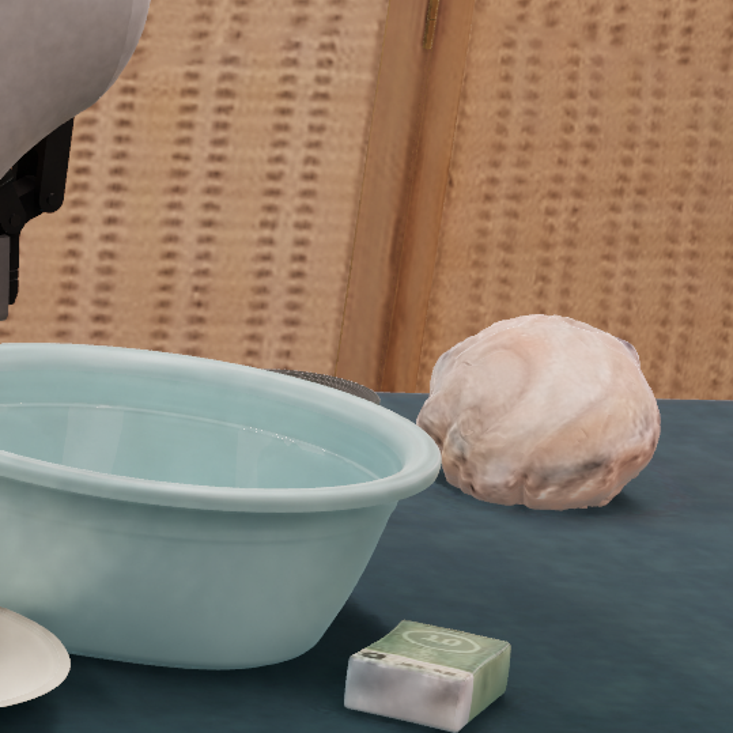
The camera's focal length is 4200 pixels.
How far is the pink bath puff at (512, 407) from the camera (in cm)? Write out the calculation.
True span ~ 12.3 cm
Endpoints: (429, 396), (659, 427)
Span in pixels = sqrt((659 - 429)**2 + (427 - 396)**2) = 232 px
Depth = focal length * true span / span in pixels = 4200 * 12.3 / 232 = 222.7 cm
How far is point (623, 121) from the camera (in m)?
2.833
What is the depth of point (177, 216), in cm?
273.8
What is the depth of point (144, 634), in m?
1.823
